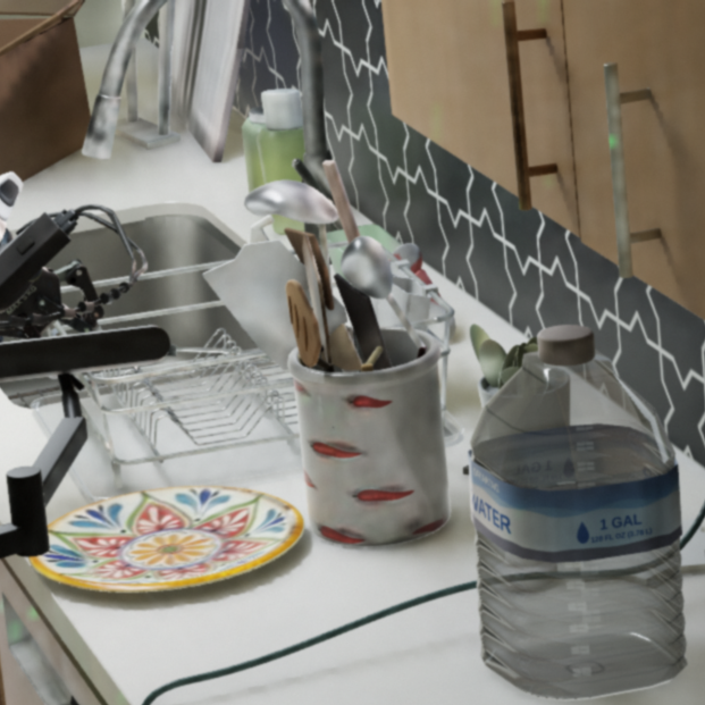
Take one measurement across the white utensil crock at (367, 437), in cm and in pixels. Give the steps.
True size ~ 13.5 cm
Edges: (300, 446), (442, 427)
Apparent size = sqrt((442 - 300)**2 + (446 - 427)**2) = 143 px
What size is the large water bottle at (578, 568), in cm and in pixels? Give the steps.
True size ~ 28.0 cm
Edges: (567, 365), (586, 699)
Apparent size = sqrt((586 - 567)**2 + (699 - 365)**2) = 335 px
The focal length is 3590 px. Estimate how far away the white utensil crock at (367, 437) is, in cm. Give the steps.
Distance = focal length * true size / apparent size = 3590 * 13.5 / 143 = 338.9 cm
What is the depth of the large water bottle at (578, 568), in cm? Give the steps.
Distance = focal length * true size / apparent size = 3590 * 28.0 / 335 = 300.1 cm
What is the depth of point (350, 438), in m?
3.335
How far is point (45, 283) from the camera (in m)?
3.547
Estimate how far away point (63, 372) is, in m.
2.823
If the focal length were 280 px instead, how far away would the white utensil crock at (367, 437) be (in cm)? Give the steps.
Distance = focal length * true size / apparent size = 280 * 13.5 / 143 = 26.4 cm
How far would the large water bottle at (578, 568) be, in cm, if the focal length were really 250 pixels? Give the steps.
Distance = focal length * true size / apparent size = 250 * 28.0 / 335 = 20.9 cm
